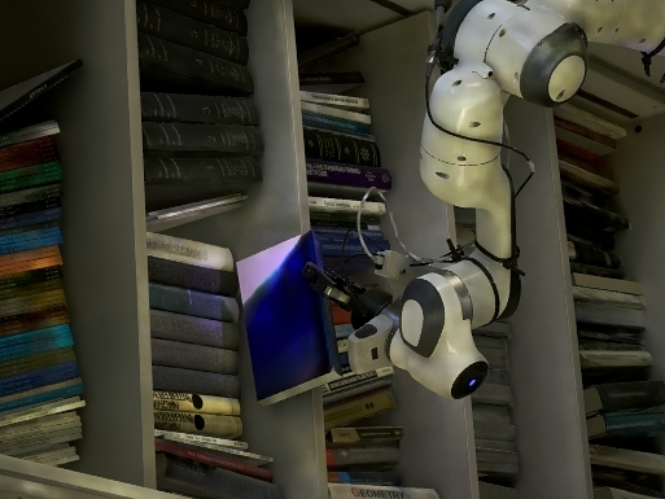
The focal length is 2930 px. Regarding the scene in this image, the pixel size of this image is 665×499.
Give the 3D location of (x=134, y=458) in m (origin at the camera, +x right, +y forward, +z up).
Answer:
(-0.271, 4.015, -0.286)

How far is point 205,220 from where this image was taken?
455.9 centimetres

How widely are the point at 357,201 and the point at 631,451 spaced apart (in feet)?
2.494

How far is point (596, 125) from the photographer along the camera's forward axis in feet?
17.725

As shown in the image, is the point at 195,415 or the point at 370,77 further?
the point at 370,77

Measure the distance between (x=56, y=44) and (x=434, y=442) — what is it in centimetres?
91.8

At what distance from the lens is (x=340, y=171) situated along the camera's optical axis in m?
4.735

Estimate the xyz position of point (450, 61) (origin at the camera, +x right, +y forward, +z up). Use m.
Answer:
(0.160, 3.984, 0.255)

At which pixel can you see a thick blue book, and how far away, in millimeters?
(291,355), 4331 millimeters

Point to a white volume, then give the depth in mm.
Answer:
(222, 258), 4483 mm

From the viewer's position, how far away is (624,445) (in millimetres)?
5324

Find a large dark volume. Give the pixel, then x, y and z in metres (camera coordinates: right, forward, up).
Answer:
(201, 113), at (-0.197, 4.413, 0.205)

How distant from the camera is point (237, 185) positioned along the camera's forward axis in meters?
4.479

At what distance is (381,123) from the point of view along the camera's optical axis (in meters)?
4.892

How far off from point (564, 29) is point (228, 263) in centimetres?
79.9

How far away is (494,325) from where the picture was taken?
5018mm

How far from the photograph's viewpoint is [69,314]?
4.156 meters

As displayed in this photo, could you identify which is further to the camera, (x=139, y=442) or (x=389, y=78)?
(x=389, y=78)

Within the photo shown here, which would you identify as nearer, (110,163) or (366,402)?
(110,163)

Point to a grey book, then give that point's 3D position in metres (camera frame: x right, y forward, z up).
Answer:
(195, 336), at (-0.205, 4.375, -0.130)

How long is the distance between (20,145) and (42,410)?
39.7cm
